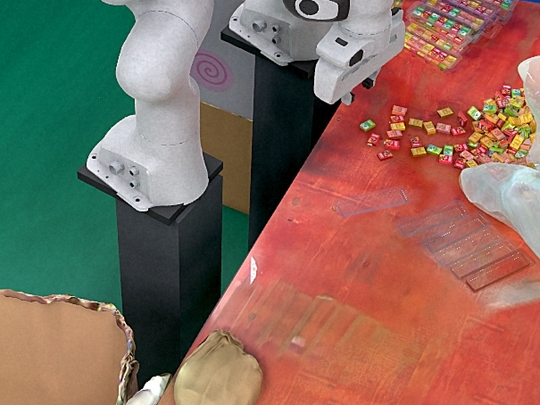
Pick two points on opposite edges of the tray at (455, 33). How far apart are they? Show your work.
Real size ≈ 13.8 cm
Edge pixels: (409, 6), (472, 33)
Size in the image = sqrt((472 - 409)^2 + (33 - 6)^2) = 69 px
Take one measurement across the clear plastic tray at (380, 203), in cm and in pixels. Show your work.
Real size ≈ 13.8 cm
Edge pixels: (335, 208), (408, 193)
Size in the image = sqrt((408 - 335)^2 + (208 - 193)^2) = 75 px
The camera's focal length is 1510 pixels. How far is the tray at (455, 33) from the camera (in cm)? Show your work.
Distance from the camera = focal length * real size / size in the image = 1510 * 13.8 / 69 = 302.0 cm
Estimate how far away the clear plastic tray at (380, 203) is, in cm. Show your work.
Distance from the camera = focal length * real size / size in the image = 1510 * 13.8 / 75 = 277.8 cm
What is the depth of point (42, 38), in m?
3.979
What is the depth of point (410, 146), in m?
2.796
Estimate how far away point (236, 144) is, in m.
3.438
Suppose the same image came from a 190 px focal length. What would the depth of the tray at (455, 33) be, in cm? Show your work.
Distance from the camera = focal length * real size / size in the image = 190 * 13.8 / 69 = 38.0 cm
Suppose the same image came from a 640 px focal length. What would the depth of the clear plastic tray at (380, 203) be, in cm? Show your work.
Distance from the camera = focal length * real size / size in the image = 640 * 13.8 / 75 = 117.8 cm
